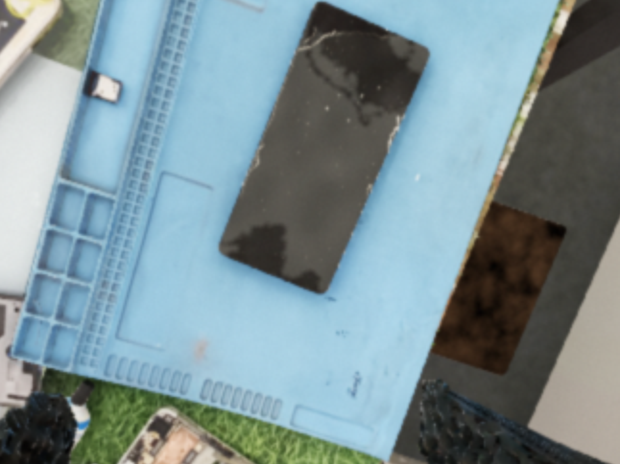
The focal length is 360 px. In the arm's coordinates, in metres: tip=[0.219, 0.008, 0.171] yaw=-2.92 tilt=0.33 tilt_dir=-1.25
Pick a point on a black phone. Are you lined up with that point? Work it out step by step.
Black phone: pixel (296, 202)
Spot straight below the gripper: (255, 309)
Offset right in the picture ≈ 0.027 m
Offset up in the picture ≈ 0.068 m
Picture right, in the arm's axes = (cos(yaw), sin(yaw)) = (cos(-2.92), sin(-2.92)) = (-0.976, -0.220)
Picture up, in the arm's axes = (-sin(yaw), cos(yaw)) = (0.220, -0.976)
Move = offset right × picture right + offset up × picture up = 0.027 × (-0.976, -0.220) + 0.068 × (0.220, -0.976) = (-0.011, -0.072) m
Target = tip + move = (0.219, 0.008) + (-0.011, -0.072) = (0.208, -0.064) m
Distance to move = √((-0.011)² + (-0.072)²) = 0.073 m
Lined up (within 0.02 m)? 0.073 ≥ 0.02, so no
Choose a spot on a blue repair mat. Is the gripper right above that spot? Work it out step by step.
Blue repair mat: pixel (177, 163)
Spot straight below the gripper: (255, 309)
Offset right in the picture ≈ -0.047 m
Offset up in the picture ≈ 0.093 m
Picture right, in the arm's axes = (cos(yaw), sin(yaw)) = (cos(-2.92), sin(-2.92)) = (-0.976, -0.220)
Picture up, in the arm's axes = (-sin(yaw), cos(yaw)) = (0.220, -0.976)
Move = offset right × picture right + offset up × picture up = -0.047 × (-0.976, -0.220) + 0.093 × (0.220, -0.976) = (0.066, -0.080) m
Target = tip + move = (0.219, 0.008) + (0.066, -0.080) = (0.285, -0.072) m
Distance to move = √(0.066² + (-0.080)²) = 0.104 m
Lined up (within 0.02 m)? 0.104 ≥ 0.02, so no
